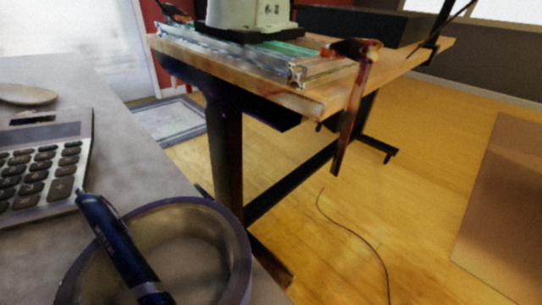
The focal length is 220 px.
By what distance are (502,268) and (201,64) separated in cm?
144.0

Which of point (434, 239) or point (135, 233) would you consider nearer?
point (135, 233)

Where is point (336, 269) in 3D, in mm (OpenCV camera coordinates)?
(271, 485, 902)

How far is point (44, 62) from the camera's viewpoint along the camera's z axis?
0.438 m

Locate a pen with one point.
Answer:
[134, 265]

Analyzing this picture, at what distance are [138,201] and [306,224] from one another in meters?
0.982

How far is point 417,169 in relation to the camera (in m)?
1.495

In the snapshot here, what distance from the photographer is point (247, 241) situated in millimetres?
134

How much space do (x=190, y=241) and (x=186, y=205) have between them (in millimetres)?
28

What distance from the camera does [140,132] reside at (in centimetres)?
26.4

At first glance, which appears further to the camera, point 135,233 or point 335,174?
point 335,174

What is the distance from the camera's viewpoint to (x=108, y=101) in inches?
12.73

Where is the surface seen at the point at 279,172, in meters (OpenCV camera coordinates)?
(0.050, 0.124, 1.360)

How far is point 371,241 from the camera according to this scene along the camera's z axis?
1019 mm

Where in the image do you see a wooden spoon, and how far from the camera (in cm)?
(44,96), 30.9 cm

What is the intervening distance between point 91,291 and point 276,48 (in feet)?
1.446

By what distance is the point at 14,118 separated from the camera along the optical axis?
0.222 meters

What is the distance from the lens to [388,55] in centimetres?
61.7

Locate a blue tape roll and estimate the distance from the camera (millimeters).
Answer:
(198, 217), 154 millimeters

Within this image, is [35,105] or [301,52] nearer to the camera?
[35,105]
